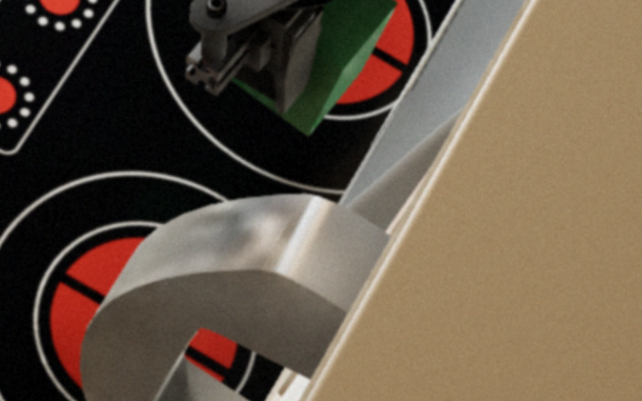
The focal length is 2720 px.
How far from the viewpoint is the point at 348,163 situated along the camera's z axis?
77.2 centimetres

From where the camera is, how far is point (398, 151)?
449mm

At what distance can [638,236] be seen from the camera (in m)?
0.322

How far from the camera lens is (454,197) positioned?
12.52 inches

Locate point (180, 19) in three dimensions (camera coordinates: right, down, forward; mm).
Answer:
(-40, -52, 777)

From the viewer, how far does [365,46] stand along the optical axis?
2.312ft

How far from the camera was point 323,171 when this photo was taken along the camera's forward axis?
0.769 metres

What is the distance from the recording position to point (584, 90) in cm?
32.9

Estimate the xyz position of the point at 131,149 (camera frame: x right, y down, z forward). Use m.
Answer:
(-0.052, -0.014, 0.756)

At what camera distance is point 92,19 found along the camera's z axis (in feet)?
2.524

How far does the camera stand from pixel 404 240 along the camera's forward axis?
1.030 feet

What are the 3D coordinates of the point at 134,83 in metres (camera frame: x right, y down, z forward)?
(-0.052, -0.033, 0.765)
